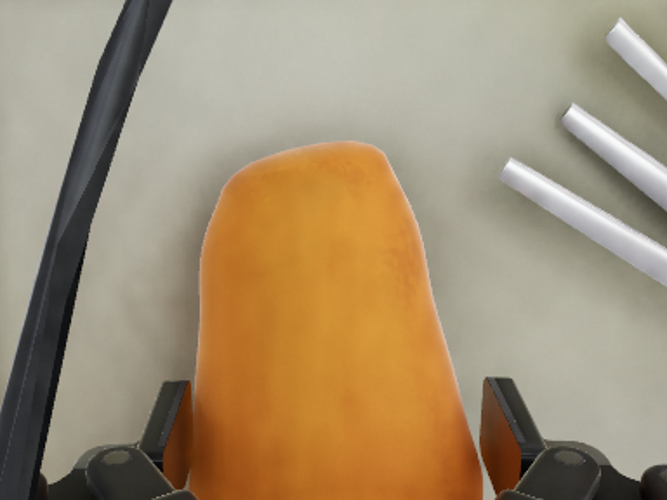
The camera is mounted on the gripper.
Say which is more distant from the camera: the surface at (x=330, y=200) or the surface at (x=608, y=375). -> the surface at (x=608, y=375)
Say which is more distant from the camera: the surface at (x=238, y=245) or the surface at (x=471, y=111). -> the surface at (x=471, y=111)
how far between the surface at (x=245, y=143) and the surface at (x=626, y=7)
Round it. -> 5 inches
